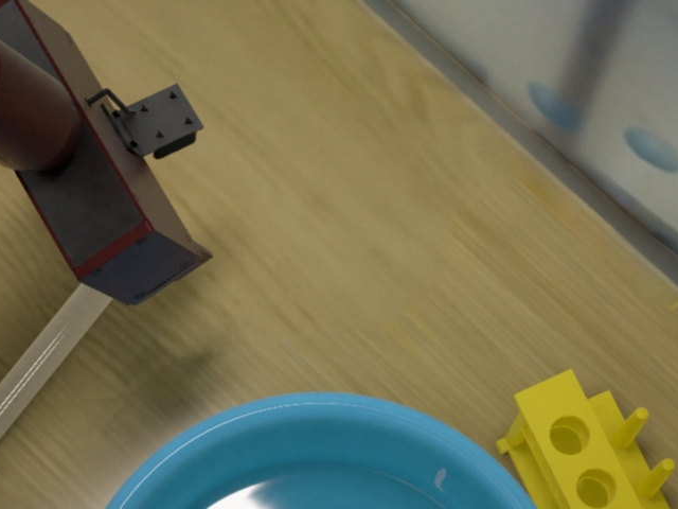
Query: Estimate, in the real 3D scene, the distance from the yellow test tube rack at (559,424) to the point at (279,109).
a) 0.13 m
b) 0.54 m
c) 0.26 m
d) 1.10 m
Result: c) 0.26 m
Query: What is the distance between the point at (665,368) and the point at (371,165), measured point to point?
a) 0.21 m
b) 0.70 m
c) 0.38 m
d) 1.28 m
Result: a) 0.21 m
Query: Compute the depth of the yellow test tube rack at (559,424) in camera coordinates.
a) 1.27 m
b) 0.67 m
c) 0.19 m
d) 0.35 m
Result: a) 1.27 m
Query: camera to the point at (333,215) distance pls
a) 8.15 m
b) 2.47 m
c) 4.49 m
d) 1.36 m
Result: d) 1.36 m
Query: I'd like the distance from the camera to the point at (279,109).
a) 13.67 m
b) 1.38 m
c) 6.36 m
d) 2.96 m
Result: b) 1.38 m
